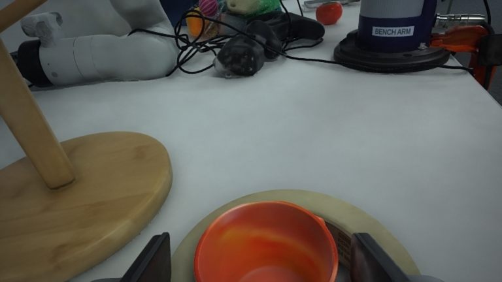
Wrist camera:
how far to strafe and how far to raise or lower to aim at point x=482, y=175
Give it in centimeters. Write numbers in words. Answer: right: sixteen centimetres and up: one centimetre
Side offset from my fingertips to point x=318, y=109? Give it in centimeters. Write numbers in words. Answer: right: seven centimetres
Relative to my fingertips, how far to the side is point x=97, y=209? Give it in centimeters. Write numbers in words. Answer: left: eleven centimetres
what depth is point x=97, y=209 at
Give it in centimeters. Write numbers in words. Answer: nineteen centimetres
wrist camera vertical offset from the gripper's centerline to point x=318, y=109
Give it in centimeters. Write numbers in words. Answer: up: six centimetres
